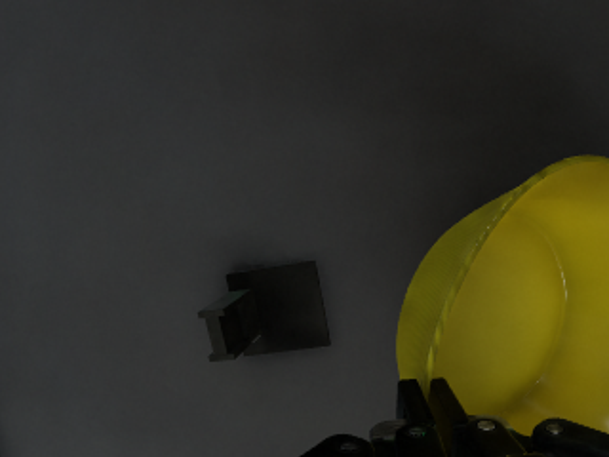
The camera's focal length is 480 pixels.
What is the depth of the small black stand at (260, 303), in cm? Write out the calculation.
Real size: about 5.9 cm
Edge pixels: (255, 268), (268, 354)
Size in the image = sqrt((268 - 255)^2 + (354 - 268)^2) = 87 px
Distance from the camera = focal length * real size / size in the image = 480 * 5.9 / 87 = 32.6 cm
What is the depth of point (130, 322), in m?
0.35
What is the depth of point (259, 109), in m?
0.29
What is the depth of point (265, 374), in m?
0.34
